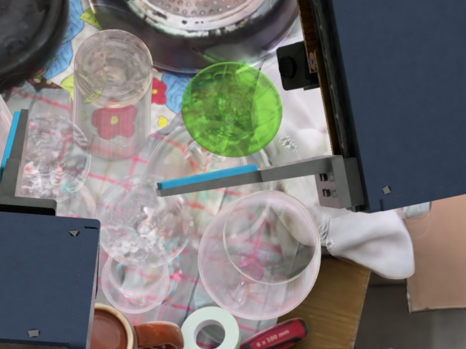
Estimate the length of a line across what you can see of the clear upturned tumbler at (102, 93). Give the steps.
Real size ≈ 6.3 cm
Endpoints: (73, 93), (151, 95)
Apparent size = √((151 − 73)² + (95 − 93)²) = 78 px
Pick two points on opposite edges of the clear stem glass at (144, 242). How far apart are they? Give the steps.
Real size ≈ 5.9 cm
Endpoints: (102, 247), (189, 238)
Apparent size = √((189 − 102)² + (247 − 238)²) = 87 px
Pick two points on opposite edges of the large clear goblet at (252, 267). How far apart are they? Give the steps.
Real size ≈ 9.6 cm
Endpoints: (227, 311), (294, 197)
Apparent size = √((294 − 227)² + (311 − 197)²) = 132 px
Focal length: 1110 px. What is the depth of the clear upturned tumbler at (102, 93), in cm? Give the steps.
Distance from the camera = focal length × real size / apparent size = 1110 × 6.3 / 78 = 89.7 cm
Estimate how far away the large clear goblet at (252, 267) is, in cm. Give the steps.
Distance from the camera = focal length × real size / apparent size = 1110 × 9.6 / 132 = 80.7 cm
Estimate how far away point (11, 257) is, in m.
0.430
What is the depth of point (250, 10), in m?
0.990
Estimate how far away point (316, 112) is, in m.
0.967
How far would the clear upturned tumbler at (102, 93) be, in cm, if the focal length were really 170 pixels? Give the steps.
Distance from the camera = focal length × real size / apparent size = 170 × 6.3 / 78 = 13.7 cm
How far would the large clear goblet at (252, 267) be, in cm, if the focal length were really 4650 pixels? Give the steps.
Distance from the camera = focal length × real size / apparent size = 4650 × 9.6 / 132 = 338.2 cm
